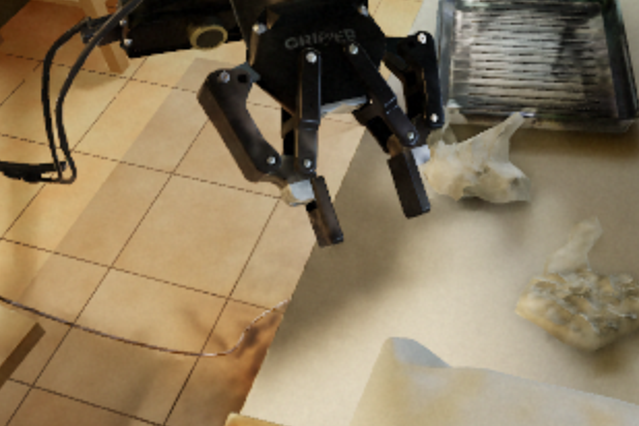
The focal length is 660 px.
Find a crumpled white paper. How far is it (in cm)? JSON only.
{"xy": [478, 168], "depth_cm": 76.8}
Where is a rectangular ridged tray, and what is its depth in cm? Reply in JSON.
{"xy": [571, 52], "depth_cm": 90.7}
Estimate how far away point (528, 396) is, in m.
0.353
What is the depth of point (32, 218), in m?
1.941
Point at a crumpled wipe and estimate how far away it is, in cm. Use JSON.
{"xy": [604, 300], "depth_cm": 66.6}
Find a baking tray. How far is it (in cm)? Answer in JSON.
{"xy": [594, 125], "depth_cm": 82.3}
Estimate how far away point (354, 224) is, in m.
0.750
